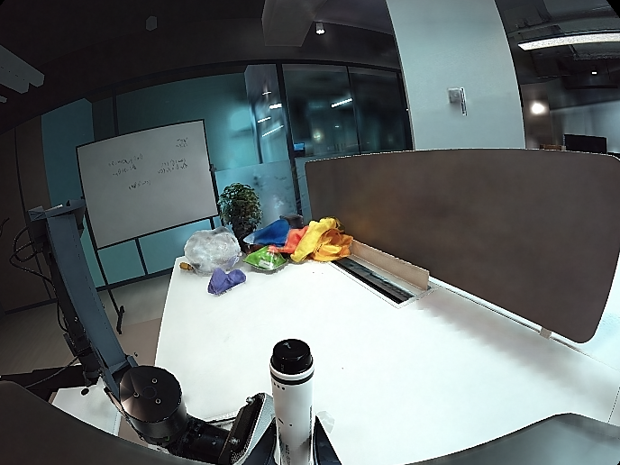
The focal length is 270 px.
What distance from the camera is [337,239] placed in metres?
0.95

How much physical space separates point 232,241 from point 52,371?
713 millimetres

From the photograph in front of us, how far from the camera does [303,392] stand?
0.08m

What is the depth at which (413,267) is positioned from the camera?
65.1cm

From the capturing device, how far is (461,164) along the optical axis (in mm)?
475

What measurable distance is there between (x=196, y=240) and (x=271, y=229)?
281 mm

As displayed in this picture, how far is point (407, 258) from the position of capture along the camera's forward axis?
713mm

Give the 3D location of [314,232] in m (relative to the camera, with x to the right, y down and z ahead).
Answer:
(0.018, 0.002, 0.942)

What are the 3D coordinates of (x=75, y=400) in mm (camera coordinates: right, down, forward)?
(-471, 334, 302)

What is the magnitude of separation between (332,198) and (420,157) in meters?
0.51

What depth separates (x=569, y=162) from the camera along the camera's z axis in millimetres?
262

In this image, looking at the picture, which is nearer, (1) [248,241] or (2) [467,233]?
(2) [467,233]

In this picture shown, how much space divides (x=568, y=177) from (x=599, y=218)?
8.3 cm

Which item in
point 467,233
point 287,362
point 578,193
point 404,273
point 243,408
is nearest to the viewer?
point 287,362

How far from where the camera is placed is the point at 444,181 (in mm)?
531

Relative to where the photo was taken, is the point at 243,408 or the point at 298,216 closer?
the point at 243,408

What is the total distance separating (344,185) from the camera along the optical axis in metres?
0.94
